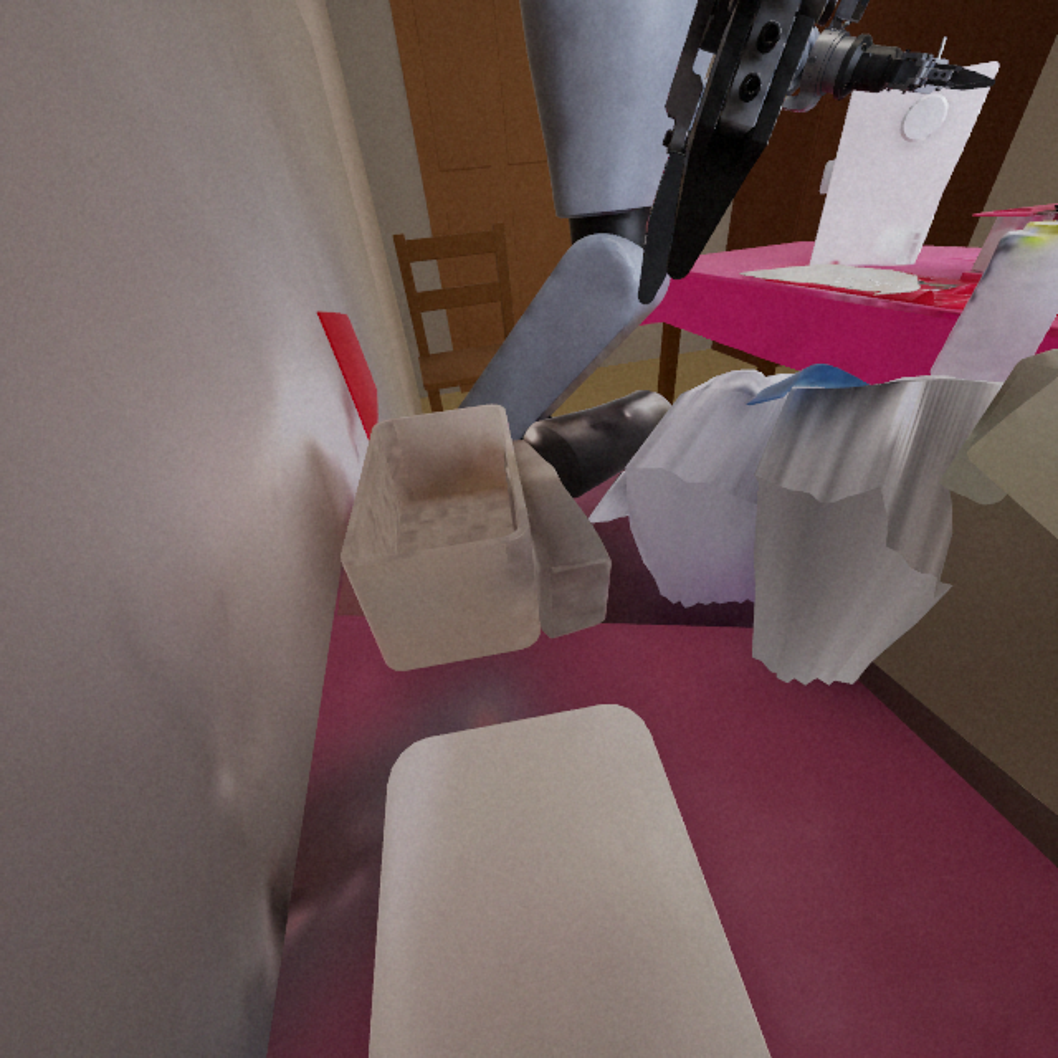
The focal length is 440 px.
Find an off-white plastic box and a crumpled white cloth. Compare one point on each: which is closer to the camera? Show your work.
Off-white plastic box: pixel (415, 500), depth ≈ 28.3 cm
Crumpled white cloth: pixel (858, 571), depth ≈ 12.0 cm
Depths: 12.0 < 28.3
Answer: crumpled white cloth
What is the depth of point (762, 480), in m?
0.13
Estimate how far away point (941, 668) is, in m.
0.13
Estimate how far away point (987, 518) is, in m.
0.11
